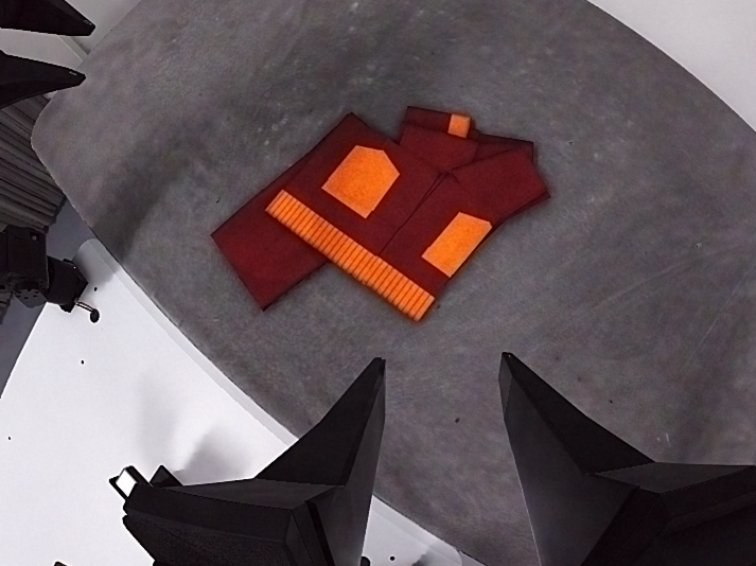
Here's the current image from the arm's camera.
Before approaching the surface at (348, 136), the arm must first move 0.082 m left and 0.022 m up.
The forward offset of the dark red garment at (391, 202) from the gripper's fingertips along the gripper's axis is 0.356 m.
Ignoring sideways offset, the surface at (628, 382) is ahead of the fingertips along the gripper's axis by 0.239 m.
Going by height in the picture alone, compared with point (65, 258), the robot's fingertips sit lower.
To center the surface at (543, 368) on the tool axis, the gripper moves 0.143 m right and 0.208 m down.
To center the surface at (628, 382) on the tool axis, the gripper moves 0.254 m right and 0.227 m down.
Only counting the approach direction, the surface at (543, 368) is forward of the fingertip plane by 0.254 m.
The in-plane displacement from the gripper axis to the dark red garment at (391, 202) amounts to 0.029 m left and 0.049 m down.
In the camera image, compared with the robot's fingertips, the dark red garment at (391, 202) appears higher.
